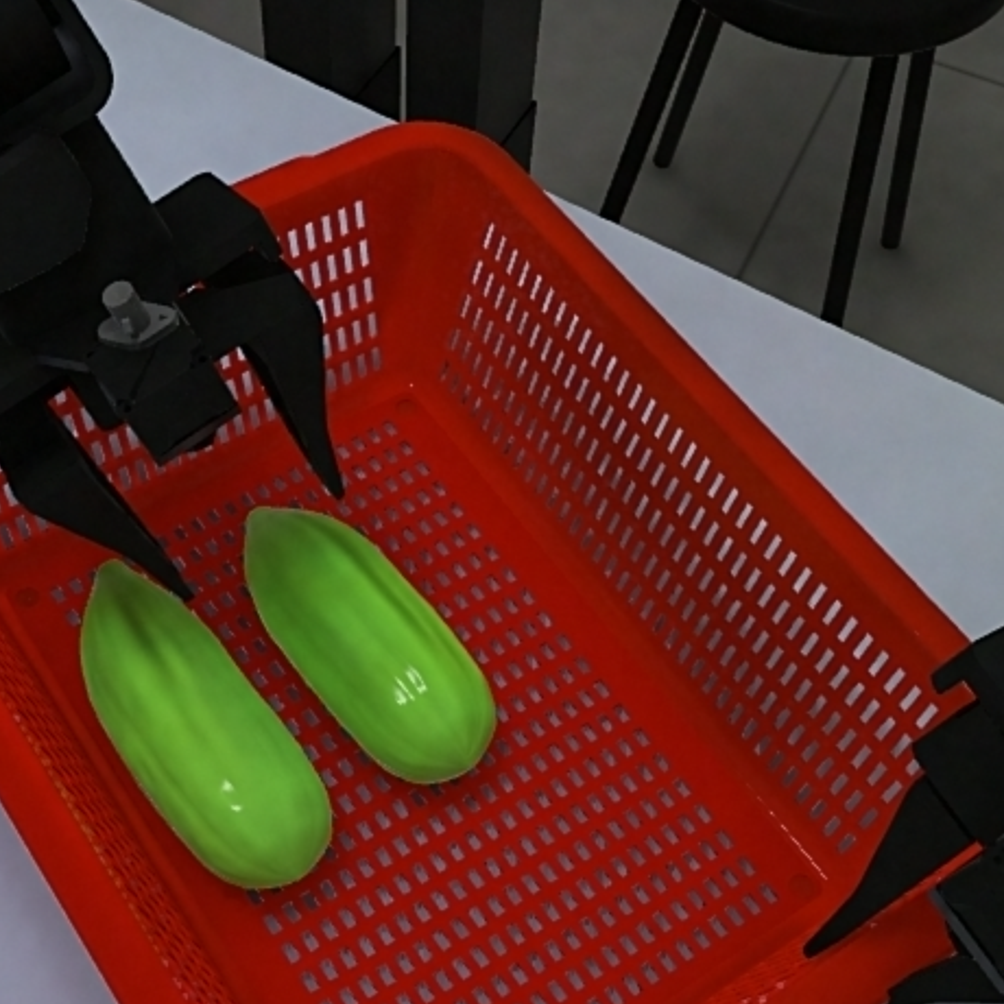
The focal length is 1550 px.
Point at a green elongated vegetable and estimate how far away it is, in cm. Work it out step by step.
Position in the image: (260, 841)
Endpoints: (132, 774), (250, 683)
Apparent size = sqrt((250 - 132)**2 + (774 - 683)**2) = 149 px
Actual size ~ 4.9 cm
Depth = focal length * actual size / apparent size = 1550 * 4.9 / 149 = 51.0 cm
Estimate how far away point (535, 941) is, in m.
0.521
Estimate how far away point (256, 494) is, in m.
0.608
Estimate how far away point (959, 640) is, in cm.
47.2
